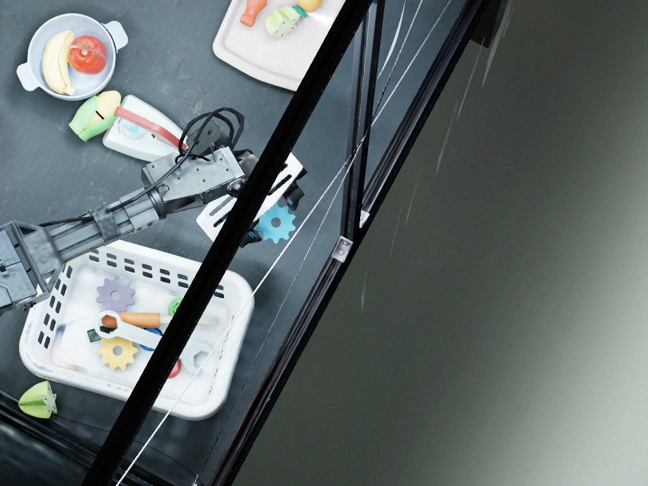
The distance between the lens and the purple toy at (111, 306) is 3.54 meters.
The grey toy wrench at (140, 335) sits 3.52 meters from the camera.
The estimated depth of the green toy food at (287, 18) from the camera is 3.60 meters.
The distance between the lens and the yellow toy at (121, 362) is 3.53 meters.
